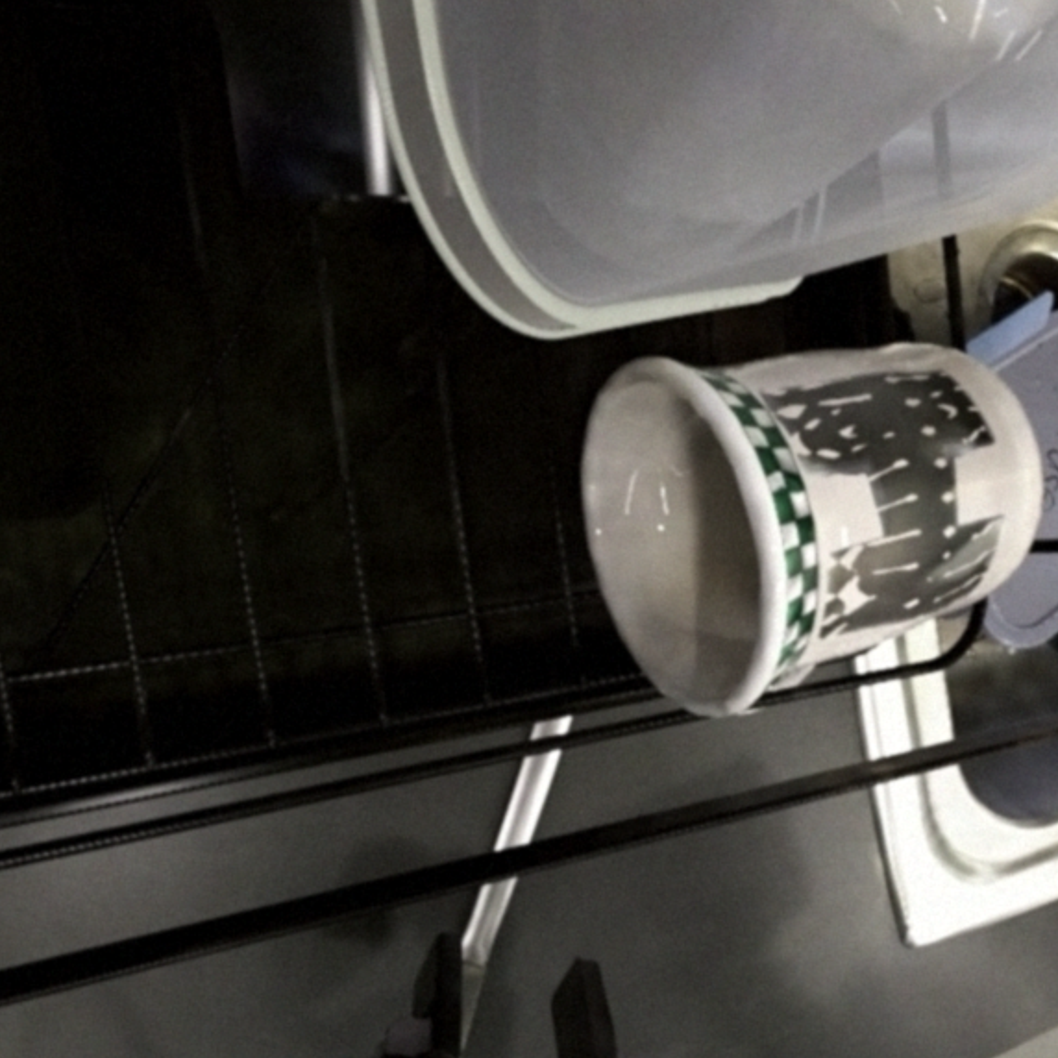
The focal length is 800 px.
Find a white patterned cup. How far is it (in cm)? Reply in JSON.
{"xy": [722, 513], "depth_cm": 23.4}
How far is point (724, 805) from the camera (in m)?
0.161
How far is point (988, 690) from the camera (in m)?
0.490
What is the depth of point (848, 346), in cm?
26.9
